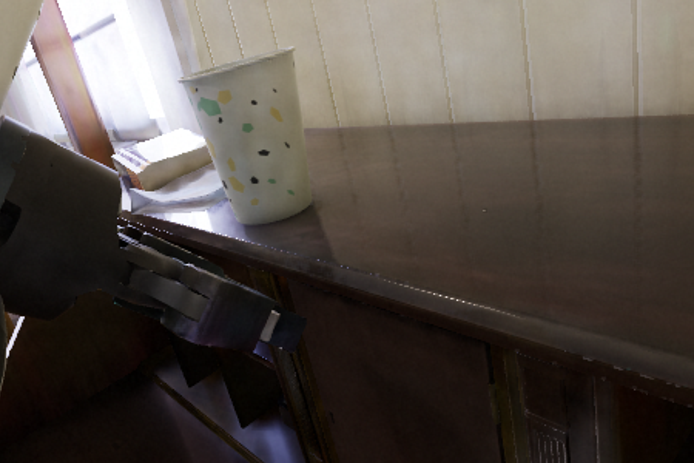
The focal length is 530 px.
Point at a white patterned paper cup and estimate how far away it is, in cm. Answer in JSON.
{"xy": [272, 173], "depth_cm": 36.7}
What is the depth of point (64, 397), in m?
0.69
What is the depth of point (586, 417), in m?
0.21
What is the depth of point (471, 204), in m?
0.32
